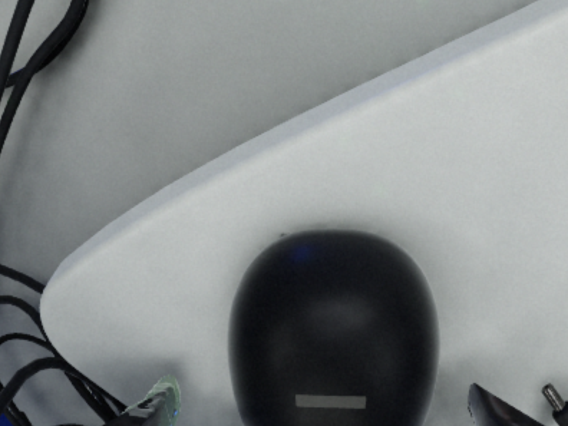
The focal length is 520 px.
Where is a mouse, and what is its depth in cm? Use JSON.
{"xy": [309, 390], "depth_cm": 12.1}
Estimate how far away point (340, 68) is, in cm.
16.4
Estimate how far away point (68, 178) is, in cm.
19.0
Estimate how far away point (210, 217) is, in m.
0.135
